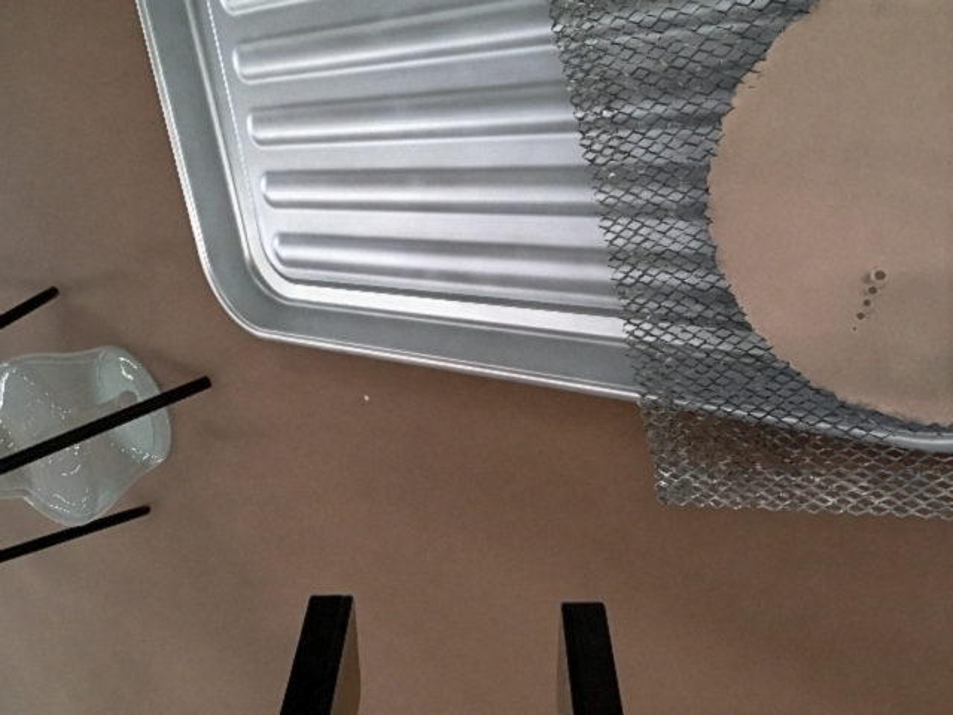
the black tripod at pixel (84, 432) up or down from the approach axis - down
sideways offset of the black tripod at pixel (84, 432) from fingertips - 14.4 cm to the left
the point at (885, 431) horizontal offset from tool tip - 8.5 cm to the right
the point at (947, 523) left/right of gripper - right
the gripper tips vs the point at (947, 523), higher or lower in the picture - lower
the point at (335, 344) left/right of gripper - left
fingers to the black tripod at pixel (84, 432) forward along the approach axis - 17.4 cm
